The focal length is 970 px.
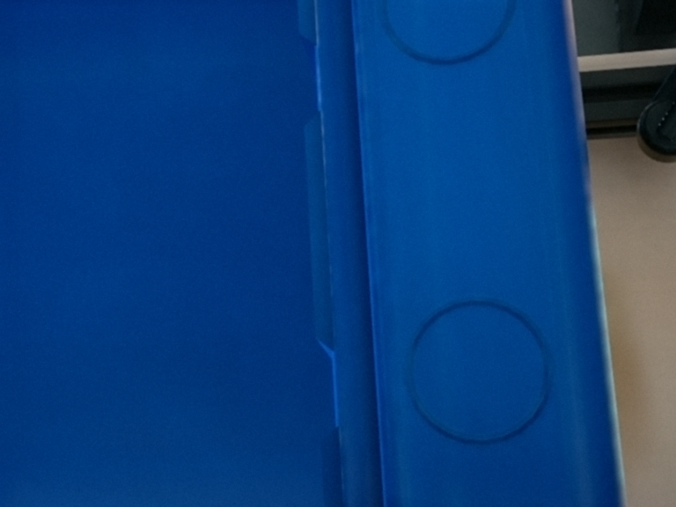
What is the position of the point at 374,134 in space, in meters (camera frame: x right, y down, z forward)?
(0.003, -0.010, 0.079)

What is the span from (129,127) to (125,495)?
4.43 inches

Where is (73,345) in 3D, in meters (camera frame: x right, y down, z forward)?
(-0.080, 0.028, 0.293)

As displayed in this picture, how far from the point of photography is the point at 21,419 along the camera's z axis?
29.1cm

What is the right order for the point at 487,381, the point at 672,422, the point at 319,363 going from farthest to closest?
the point at 672,422 → the point at 319,363 → the point at 487,381

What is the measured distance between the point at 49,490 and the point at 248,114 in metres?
0.128

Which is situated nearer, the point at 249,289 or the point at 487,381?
the point at 487,381

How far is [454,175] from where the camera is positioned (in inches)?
3.04

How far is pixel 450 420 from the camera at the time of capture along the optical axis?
74 mm

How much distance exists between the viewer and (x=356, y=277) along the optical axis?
8.9 centimetres

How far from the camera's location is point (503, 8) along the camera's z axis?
0.259ft

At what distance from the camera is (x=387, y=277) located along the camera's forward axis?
0.077 metres

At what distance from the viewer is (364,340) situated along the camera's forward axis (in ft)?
0.289

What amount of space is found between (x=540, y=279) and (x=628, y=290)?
289mm

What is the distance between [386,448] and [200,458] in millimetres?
214

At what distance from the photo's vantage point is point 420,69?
79mm

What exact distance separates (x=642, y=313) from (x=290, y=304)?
13.7cm

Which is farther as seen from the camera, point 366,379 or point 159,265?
point 159,265

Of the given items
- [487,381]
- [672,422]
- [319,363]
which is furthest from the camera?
[672,422]

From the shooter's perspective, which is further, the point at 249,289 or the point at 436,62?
the point at 249,289

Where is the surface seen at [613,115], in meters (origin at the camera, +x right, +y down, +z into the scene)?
(0.097, -0.049, 0.346)

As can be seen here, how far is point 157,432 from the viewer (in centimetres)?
28.4
